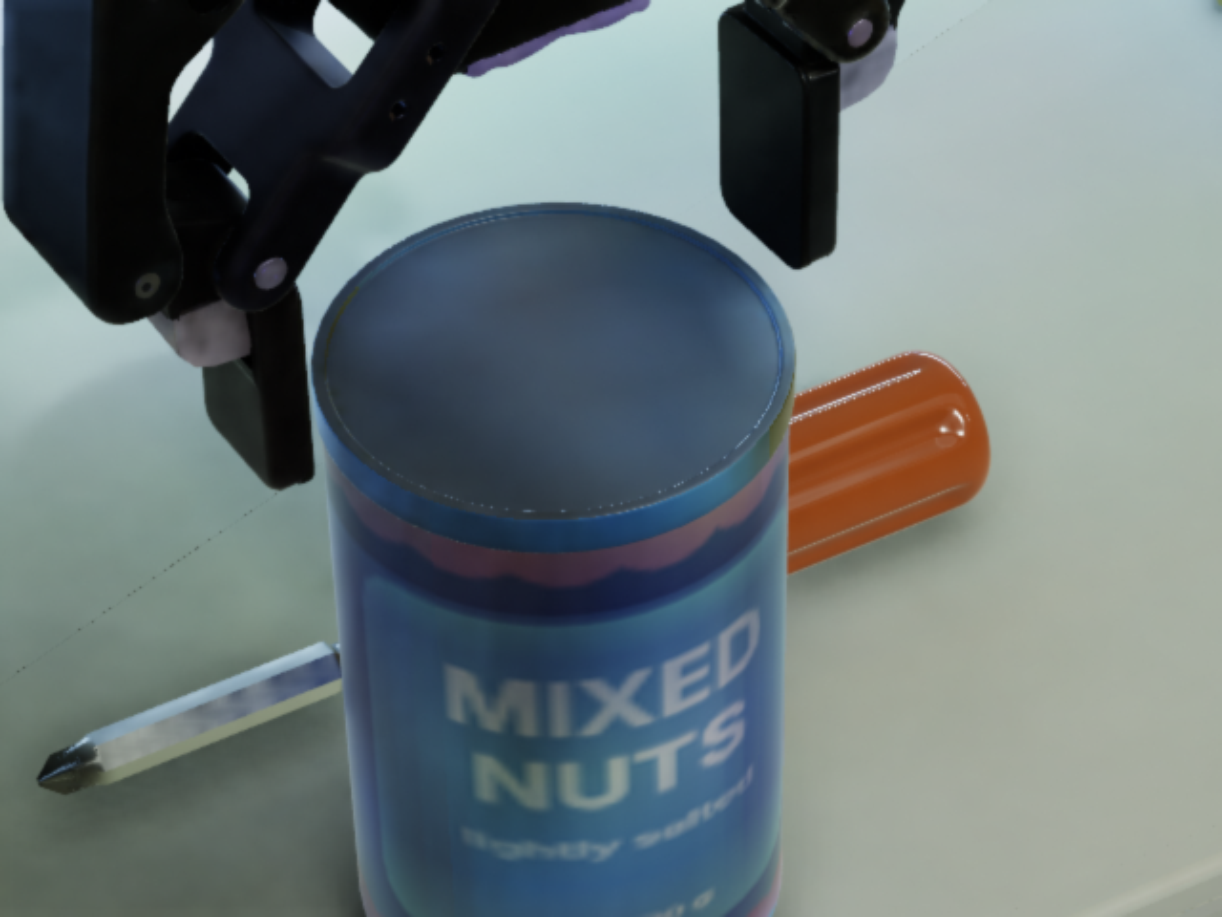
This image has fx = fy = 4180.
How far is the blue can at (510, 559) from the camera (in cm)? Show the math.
Actual span ~ 7.0 cm
Edge pixels: (332, 559), (786, 559)
Span in pixels = 786 - 332 = 454 px
Depth = focal length * actual span / span in pixels = 4180 * 7.0 / 454 = 64.4 cm
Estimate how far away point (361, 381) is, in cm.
62.9
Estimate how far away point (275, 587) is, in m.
0.763
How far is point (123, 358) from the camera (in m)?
0.811
